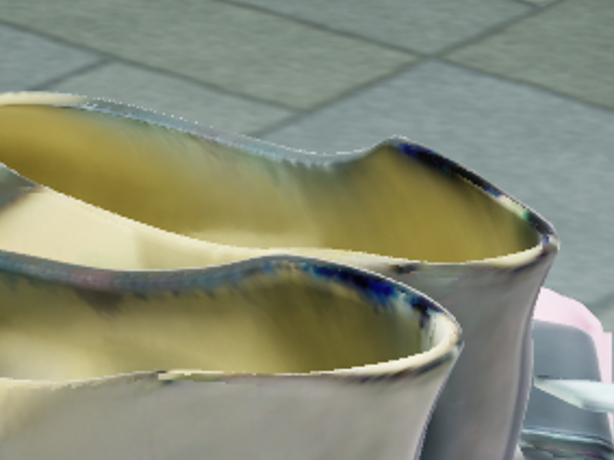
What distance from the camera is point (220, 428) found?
63.6 cm

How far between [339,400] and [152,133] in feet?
0.71

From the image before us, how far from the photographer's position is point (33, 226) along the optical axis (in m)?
0.78

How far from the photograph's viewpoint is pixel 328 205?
805 mm

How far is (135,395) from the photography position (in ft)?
2.10

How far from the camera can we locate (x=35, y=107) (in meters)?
0.84

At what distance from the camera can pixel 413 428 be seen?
649 millimetres

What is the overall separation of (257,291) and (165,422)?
73 millimetres

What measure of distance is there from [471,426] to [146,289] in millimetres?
75

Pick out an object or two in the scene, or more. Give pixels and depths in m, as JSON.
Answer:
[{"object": "shiny gold-beige shoe", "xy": [157, 393], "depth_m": 0.638}]

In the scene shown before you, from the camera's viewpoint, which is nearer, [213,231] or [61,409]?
[61,409]

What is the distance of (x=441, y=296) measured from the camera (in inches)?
27.18

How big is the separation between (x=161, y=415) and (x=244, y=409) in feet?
0.05

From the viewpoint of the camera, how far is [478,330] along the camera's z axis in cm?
69.7

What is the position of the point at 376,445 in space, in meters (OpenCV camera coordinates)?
(0.013, 0.041, 0.643)

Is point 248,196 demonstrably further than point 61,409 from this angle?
Yes

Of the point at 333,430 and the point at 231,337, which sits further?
the point at 231,337

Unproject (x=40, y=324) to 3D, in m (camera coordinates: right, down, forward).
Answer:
(-0.059, 0.021, 0.743)
